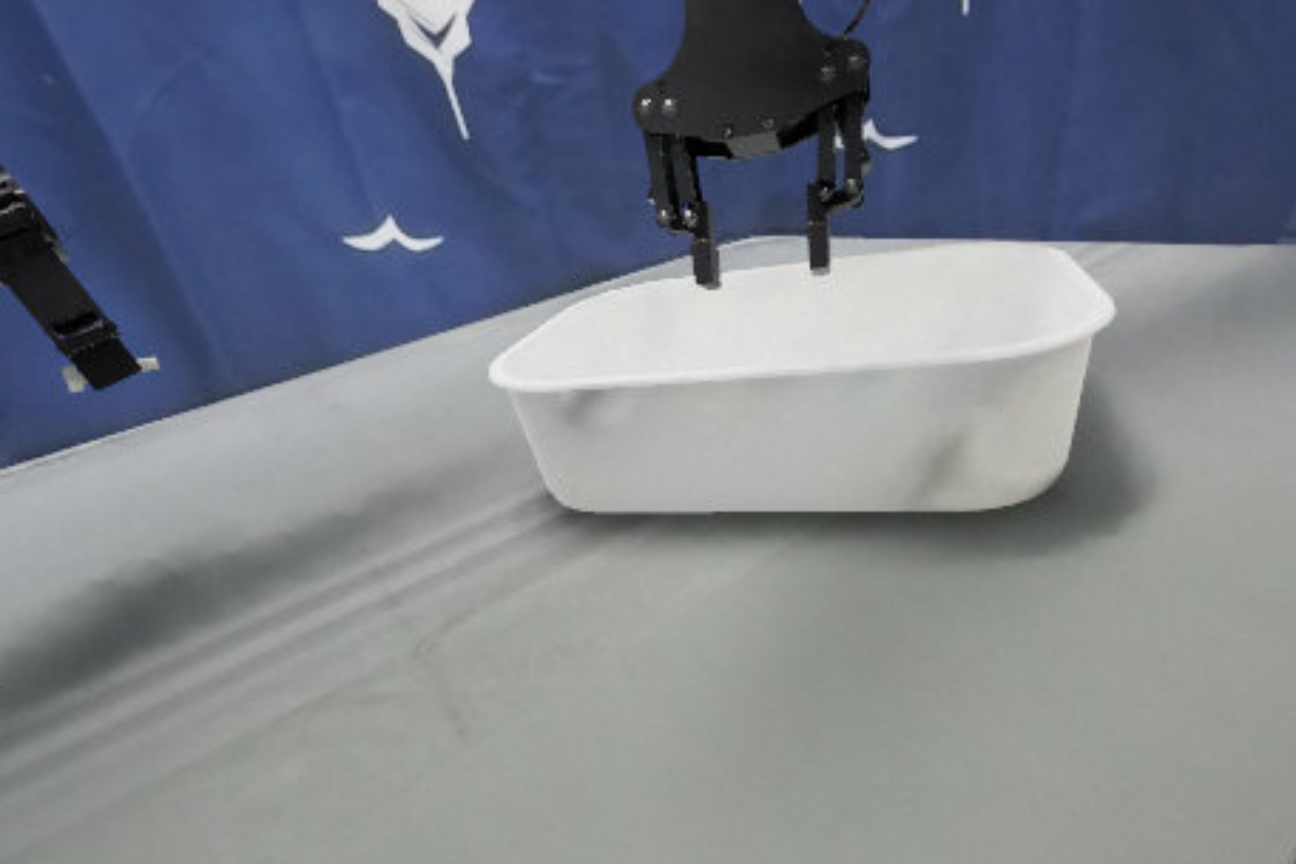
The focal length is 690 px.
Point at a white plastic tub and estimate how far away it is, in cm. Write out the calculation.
Position in the image: (831, 382)
Edges: (489, 376), (1082, 376)
Apparent span = 1082 - 489 = 593 px
Real span ≈ 21.2 cm
Depth = focal length · real span / apparent span = 690 · 21.2 / 593 = 24.7 cm
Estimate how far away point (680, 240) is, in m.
0.793
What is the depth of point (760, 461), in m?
0.254
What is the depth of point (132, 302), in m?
0.538
